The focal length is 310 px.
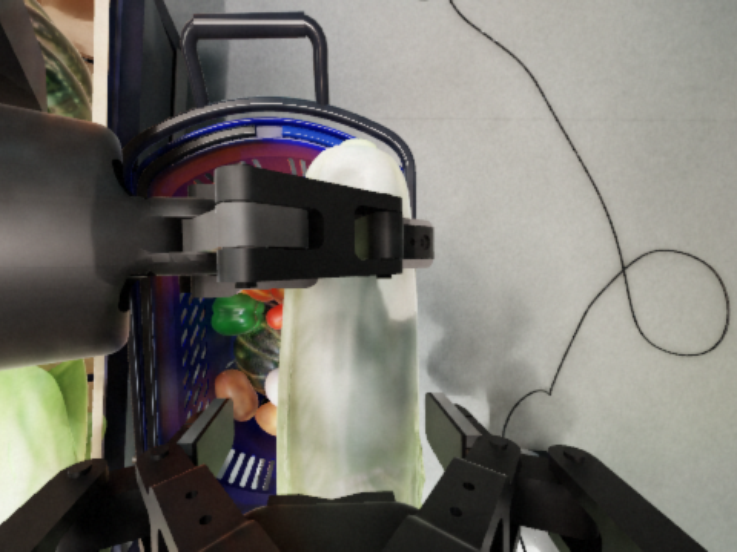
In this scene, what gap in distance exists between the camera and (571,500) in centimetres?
8.9

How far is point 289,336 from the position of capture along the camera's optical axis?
0.137m

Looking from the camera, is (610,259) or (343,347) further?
(610,259)

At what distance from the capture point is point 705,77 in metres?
0.771

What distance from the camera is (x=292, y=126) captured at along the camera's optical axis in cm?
32.8

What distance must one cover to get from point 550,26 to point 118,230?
3.141 feet

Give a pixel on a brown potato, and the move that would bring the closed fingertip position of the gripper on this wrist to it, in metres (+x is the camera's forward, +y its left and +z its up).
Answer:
(243, 396), offset (0.315, 0.181, -0.126)

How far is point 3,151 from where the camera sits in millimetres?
57

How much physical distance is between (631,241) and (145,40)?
1.027 meters

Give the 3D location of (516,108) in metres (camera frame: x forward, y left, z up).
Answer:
(0.723, -0.314, 0.372)

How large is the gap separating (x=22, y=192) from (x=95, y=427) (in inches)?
10.46

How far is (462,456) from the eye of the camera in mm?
104

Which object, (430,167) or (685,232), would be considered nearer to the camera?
(430,167)

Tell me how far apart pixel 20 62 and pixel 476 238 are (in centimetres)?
72.8

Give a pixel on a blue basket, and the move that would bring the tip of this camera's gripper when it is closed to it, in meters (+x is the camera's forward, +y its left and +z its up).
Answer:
(232,138), offset (0.176, 0.132, 0.212)

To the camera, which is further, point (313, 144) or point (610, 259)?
point (610, 259)

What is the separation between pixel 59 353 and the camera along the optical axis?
0.072 metres

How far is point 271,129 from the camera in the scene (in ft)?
1.077

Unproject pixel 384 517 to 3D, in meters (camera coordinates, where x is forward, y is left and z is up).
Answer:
(0.069, -0.002, -0.053)
